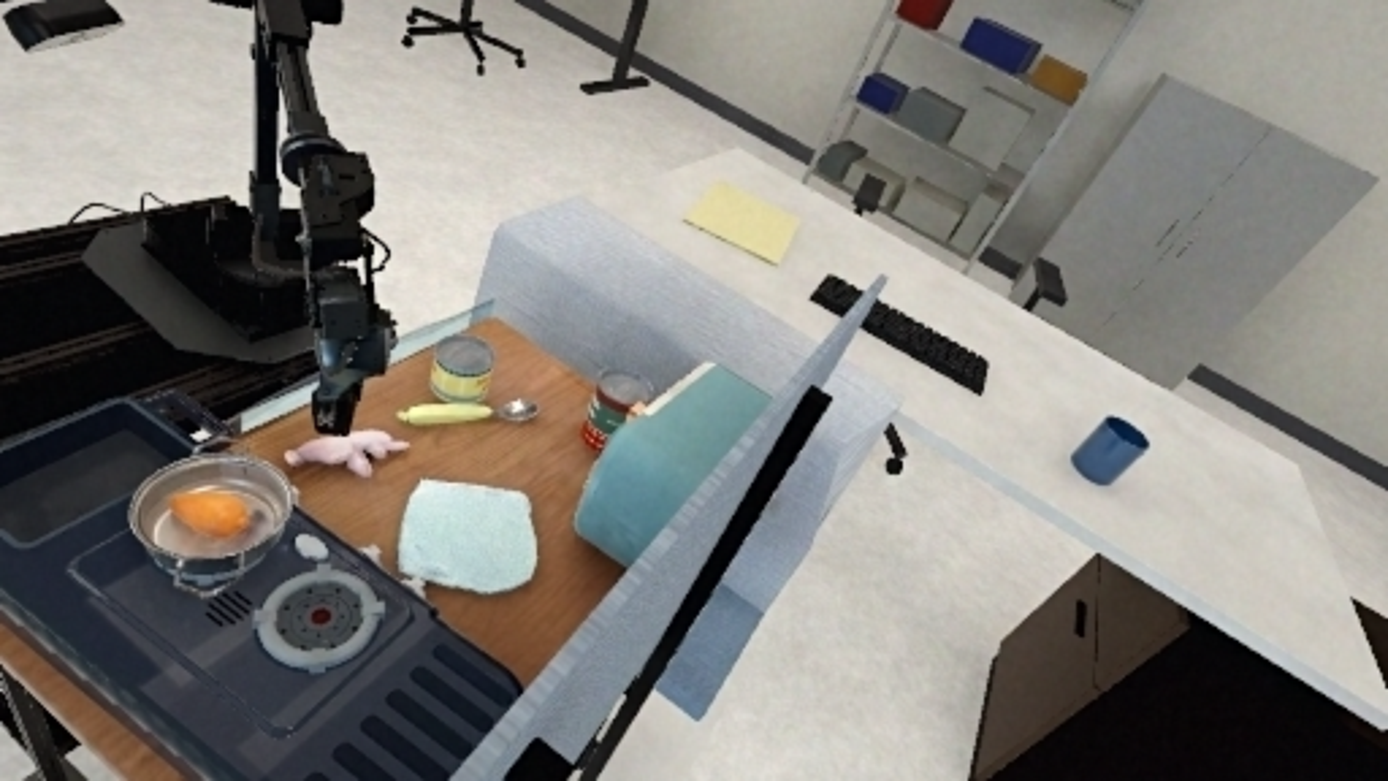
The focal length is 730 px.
- the light blue cloth at x=502, y=543 or the black computer keyboard at x=966, y=372 farther away: The black computer keyboard.
- distance the black computer keyboard at x=966, y=372 to the silver pot at x=161, y=541: 120.7 centimeters.
- estimated depth of the silver pot at x=161, y=541: 53.3 centimeters.
- object width the light blue cloth at x=502, y=543: 12.5 centimeters.
- less depth (the pink plush toy at x=326, y=451 vs the spoon at x=516, y=408): The pink plush toy.
